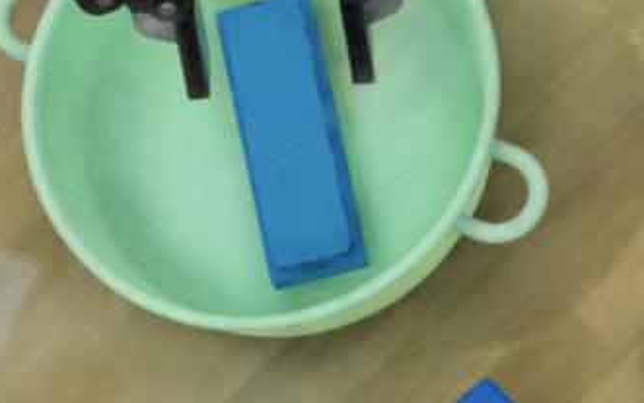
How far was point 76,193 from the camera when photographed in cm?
160.3

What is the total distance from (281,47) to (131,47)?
0.179ft

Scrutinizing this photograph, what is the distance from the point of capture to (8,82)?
1.650 m

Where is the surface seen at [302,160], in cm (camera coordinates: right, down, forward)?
(-0.6, -1.3, 160.3)

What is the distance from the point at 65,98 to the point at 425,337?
0.463 feet

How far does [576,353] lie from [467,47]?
0.107 meters

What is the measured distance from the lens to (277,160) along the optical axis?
160.5 cm

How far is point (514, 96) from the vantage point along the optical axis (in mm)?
1613

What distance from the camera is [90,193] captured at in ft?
5.304

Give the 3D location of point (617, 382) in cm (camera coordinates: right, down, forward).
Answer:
(9.4, 5.8, 158.1)

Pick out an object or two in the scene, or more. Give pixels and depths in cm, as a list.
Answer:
- blue toy block [290,213]: 160.0 cm

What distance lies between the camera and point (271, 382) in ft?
5.262

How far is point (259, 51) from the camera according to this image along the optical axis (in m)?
1.616

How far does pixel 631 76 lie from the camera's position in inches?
63.27

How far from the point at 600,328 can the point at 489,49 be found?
3.92 inches
